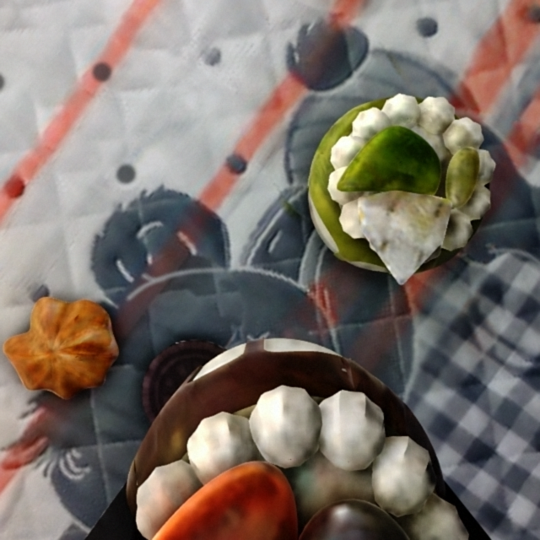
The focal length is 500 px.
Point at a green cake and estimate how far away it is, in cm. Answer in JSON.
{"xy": [405, 166], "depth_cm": 16.2}
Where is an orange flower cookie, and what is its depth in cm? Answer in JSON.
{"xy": [67, 341], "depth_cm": 20.3}
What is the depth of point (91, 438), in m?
0.215
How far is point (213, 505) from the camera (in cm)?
7.1
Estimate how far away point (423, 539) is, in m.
0.082
